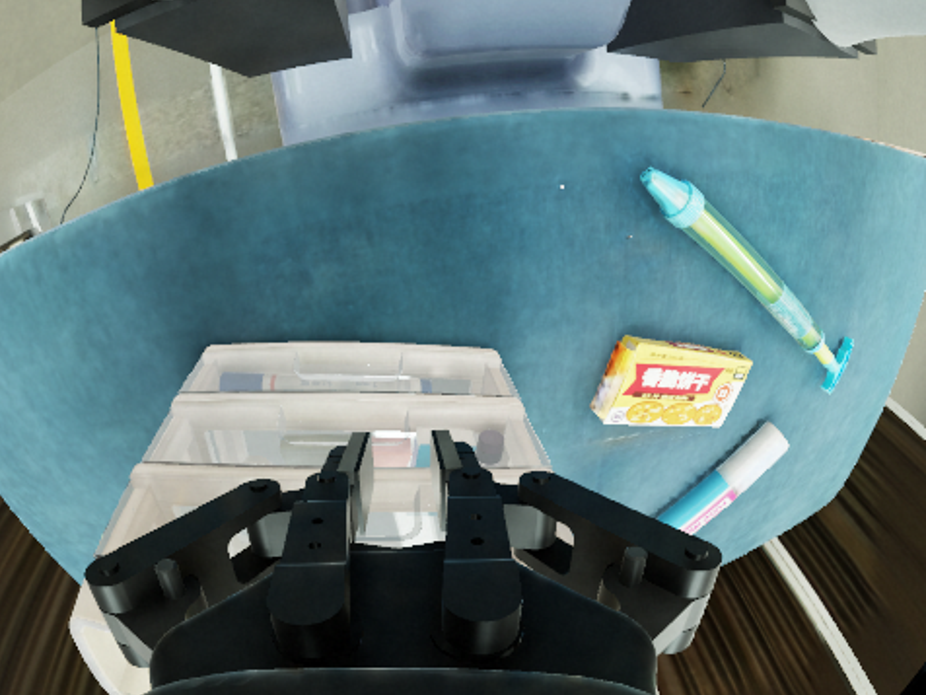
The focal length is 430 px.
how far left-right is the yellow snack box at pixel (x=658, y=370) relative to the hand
Right: 7.9 inches.

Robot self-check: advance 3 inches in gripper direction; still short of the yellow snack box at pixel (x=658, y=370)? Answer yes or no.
Yes.

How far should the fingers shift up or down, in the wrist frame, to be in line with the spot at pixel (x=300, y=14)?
Up: 11.0 inches.

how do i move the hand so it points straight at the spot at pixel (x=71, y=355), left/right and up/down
Left: 10.8 inches, up: 0.6 inches.

